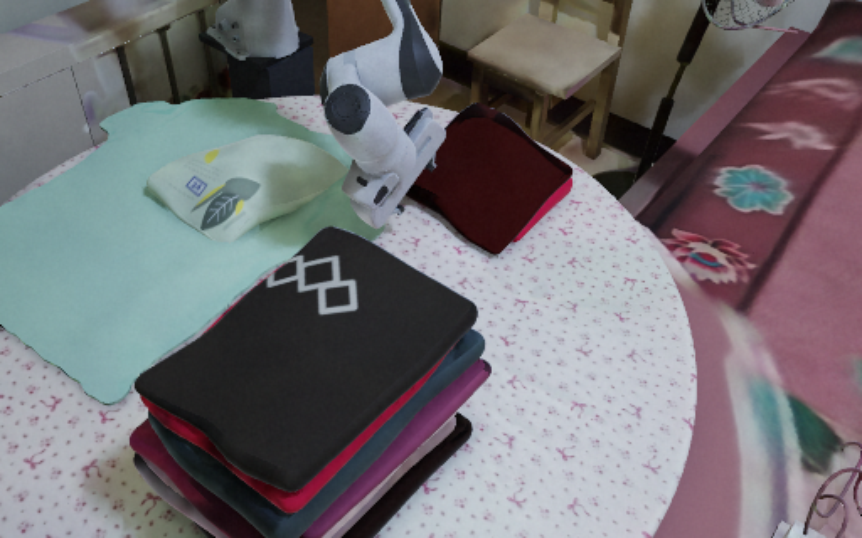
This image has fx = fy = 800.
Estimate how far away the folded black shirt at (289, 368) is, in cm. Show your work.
Physical span ~ 31.1 cm
Edges: (210, 442), (404, 262)
Span in pixels = sqrt((404 - 210)**2 + (442 - 262)**2) = 265 px
Depth = focal length * physical span / span in pixels = 800 * 31.1 / 265 = 93.9 cm
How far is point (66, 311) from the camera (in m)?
1.225
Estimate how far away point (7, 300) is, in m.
1.237
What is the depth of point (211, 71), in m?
2.007
